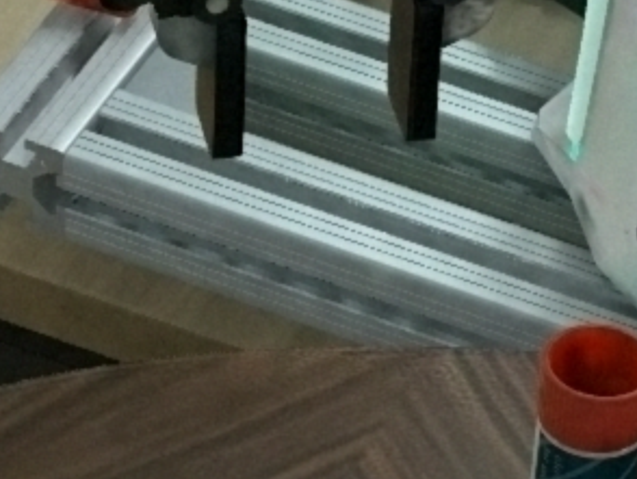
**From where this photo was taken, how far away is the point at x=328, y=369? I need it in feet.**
4.7 feet

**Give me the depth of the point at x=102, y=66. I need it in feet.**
5.8 feet

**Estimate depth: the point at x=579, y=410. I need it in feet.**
4.2 feet

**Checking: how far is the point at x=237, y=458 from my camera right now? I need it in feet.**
4.6 feet

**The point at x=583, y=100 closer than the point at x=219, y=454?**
no

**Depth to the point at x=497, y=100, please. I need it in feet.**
5.8 feet

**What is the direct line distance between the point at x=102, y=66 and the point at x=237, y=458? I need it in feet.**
1.3 feet

